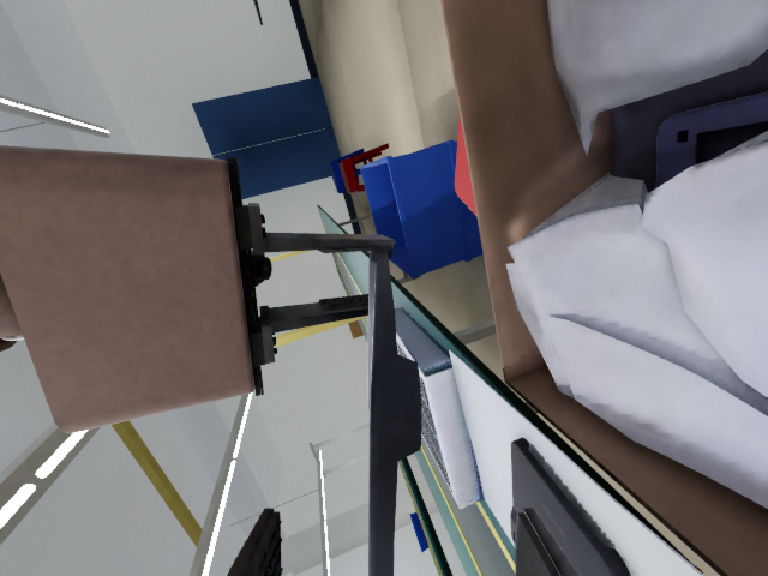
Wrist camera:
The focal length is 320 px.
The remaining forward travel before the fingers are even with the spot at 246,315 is 9 centimetres.
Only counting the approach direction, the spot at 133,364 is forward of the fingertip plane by 6 centimetres.
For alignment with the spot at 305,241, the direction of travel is left.
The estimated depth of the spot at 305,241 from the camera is 20 centimetres.
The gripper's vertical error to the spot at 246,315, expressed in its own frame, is 7 centimetres up.
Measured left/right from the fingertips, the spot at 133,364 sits 14 centimetres left.
